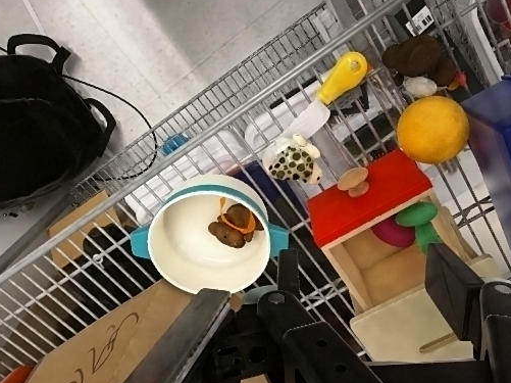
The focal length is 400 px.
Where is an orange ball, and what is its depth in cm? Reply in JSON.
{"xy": [421, 124], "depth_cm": 36.4}
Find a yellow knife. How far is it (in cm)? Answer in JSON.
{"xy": [336, 83], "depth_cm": 38.2}
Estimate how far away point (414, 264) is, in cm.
44.4
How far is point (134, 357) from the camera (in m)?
0.349
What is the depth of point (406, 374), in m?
0.090
